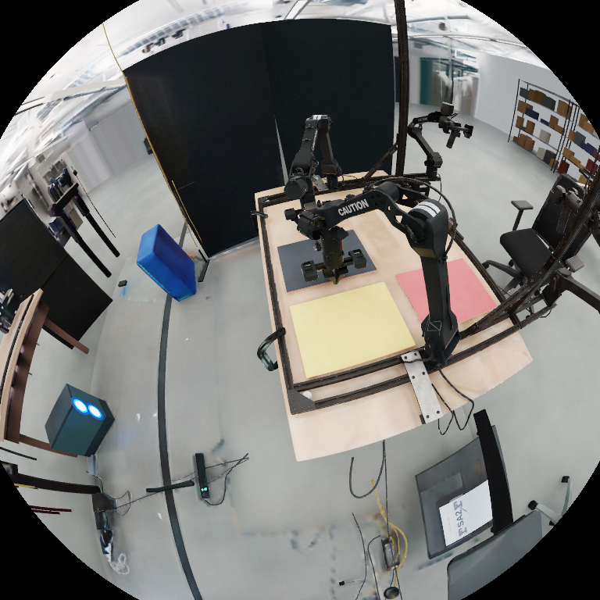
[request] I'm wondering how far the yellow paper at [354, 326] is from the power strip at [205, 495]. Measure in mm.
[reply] 1322
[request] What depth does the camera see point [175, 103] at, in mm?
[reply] 992
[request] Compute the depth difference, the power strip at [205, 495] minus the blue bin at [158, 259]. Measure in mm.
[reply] -547
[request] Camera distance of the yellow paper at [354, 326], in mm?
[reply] 634
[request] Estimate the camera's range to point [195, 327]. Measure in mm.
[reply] 1690
